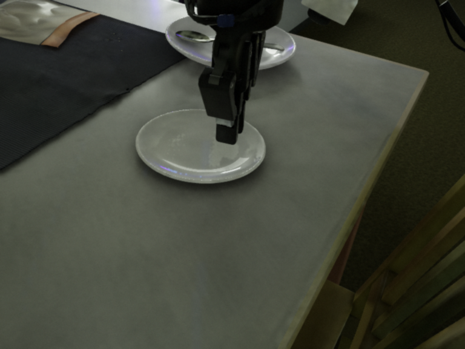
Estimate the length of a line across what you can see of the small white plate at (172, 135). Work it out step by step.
Real size ≈ 13.8 cm
Opposite edges: (135, 140), (265, 152)
Size in pixels = √((265 − 135)² + (152 − 140)²) = 131 px
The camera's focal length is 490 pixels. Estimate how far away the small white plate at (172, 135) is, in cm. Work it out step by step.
Depth = focal length × real size / size in pixels = 490 × 13.8 / 131 = 51.6 cm
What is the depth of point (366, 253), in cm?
150.2
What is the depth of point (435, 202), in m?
1.74
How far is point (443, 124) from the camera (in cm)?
219.4
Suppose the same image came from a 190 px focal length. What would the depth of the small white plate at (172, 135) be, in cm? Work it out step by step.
Depth = focal length × real size / size in pixels = 190 × 13.8 / 131 = 20.0 cm
